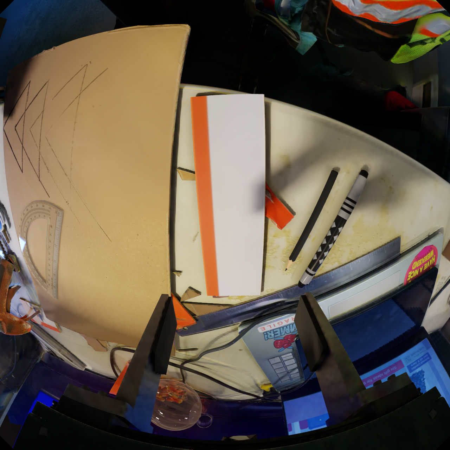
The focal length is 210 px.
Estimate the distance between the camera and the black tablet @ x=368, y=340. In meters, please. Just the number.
0.245
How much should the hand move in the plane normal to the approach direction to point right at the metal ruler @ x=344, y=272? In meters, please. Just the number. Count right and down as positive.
[0.130, 0.038]
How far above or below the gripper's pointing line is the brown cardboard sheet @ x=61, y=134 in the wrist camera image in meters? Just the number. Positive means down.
-0.118
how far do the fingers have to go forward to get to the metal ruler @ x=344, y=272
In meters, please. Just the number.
0.087
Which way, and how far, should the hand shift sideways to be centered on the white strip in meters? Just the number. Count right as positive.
-0.008
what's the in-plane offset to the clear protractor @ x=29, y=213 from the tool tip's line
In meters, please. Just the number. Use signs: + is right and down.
[-0.247, -0.039]
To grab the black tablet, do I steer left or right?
right
